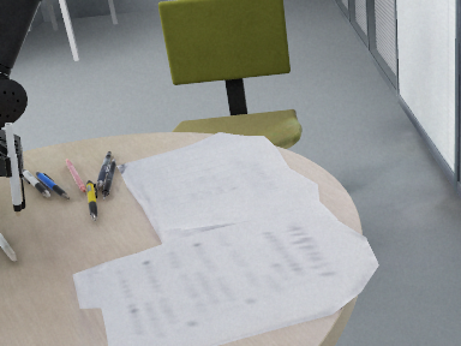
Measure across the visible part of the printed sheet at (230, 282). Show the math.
Actual size ≈ 30.6 cm
Opposite edges: (103, 317), (369, 245)
Size in the image = sqrt((369 - 103)^2 + (317 - 245)^2) = 276 px
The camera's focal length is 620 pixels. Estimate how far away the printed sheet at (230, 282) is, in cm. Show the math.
Distance from the camera = focal length * actual size / size in the image = 620 * 30.6 / 276 = 68.7 cm
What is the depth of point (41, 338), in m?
0.64
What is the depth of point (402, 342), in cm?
169.0
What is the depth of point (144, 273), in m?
0.73
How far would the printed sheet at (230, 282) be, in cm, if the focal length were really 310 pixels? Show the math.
Distance from the camera = focal length * actual size / size in the image = 310 * 30.6 / 276 = 34.4 cm
